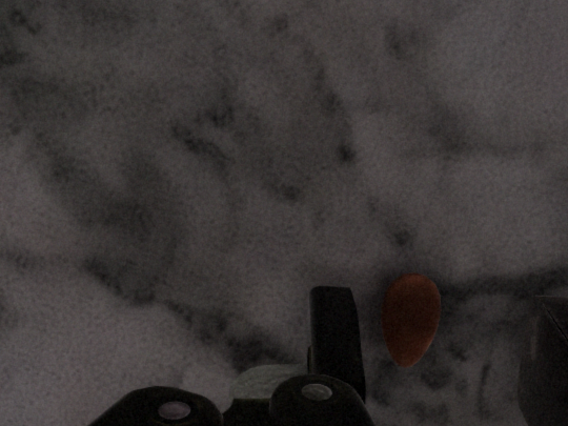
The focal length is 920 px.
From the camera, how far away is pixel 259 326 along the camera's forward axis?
0.183 metres

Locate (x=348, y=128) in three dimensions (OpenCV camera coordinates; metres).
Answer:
(0.012, -0.016, 0.171)

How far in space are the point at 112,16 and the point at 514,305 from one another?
94 millimetres

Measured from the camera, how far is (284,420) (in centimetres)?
11.4

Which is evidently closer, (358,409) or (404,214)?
(358,409)

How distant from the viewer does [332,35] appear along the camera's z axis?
16.5 cm

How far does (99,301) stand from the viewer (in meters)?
0.182

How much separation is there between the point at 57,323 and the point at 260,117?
58 mm

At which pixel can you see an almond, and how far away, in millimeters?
(403,330), 174 millimeters

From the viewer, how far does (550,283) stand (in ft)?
0.592

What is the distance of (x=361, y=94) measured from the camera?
16.9 cm

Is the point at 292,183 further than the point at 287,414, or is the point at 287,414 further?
the point at 292,183

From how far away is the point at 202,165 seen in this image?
0.173 m

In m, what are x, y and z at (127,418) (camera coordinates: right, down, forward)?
(-0.019, 0.025, 0.112)

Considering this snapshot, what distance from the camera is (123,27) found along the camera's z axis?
165 millimetres

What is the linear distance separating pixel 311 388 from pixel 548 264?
7.7 centimetres

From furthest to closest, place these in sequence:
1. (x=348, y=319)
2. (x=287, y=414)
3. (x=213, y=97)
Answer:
1. (x=213, y=97)
2. (x=348, y=319)
3. (x=287, y=414)
